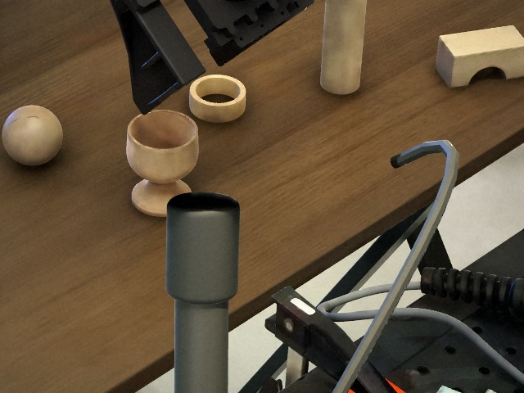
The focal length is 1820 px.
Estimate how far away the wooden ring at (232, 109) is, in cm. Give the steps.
Actual size ≈ 4.0 cm
Edges: (189, 98), (245, 98)
Size in the image = 245 - 189 = 56 px
Depth = focal length * actual size / size in the image = 1820 * 4.0 / 56 = 130.0 cm
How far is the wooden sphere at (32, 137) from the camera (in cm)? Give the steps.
Actual size ≈ 4.0 cm
Edges: (32, 105), (32, 165)
Size in the image = 165 - 105 = 60 px
Depth = focal length * actual size / size in the image = 1820 * 4.0 / 60 = 121.3 cm
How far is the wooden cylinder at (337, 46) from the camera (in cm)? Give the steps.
Actual size ≈ 2.9 cm
Edges: (322, 45), (362, 48)
Size in the image = sqrt((362 - 322)^2 + (48 - 45)^2) = 40 px
Depth = focal length * actual size / size in the image = 1820 * 2.9 / 40 = 131.9 cm
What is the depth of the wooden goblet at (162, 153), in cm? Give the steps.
Actual size ≈ 7.1 cm
Edges: (162, 109), (162, 216)
Size in the image = 216 - 109 = 107 px
Depth = focal length * actual size / size in the image = 1820 * 7.1 / 107 = 120.8 cm
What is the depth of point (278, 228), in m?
1.213
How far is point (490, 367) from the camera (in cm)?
105.9
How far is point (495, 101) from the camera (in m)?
1.344
